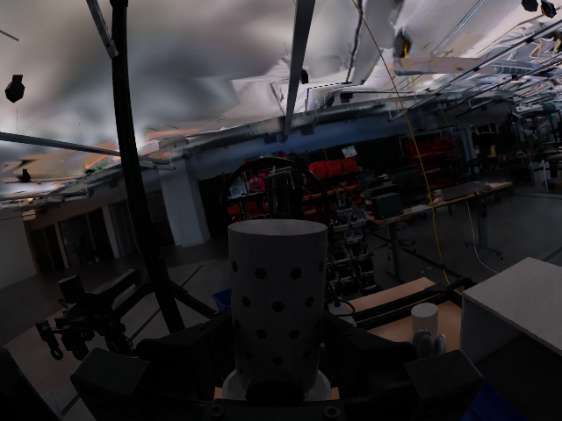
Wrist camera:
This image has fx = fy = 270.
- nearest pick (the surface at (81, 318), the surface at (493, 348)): the surface at (493, 348)
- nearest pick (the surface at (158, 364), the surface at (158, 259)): the surface at (158, 364)
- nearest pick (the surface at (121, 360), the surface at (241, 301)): the surface at (121, 360)
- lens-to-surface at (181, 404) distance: 9.3 centimeters
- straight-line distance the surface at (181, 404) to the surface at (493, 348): 48.2 centimeters
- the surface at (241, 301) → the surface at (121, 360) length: 7.1 centimeters
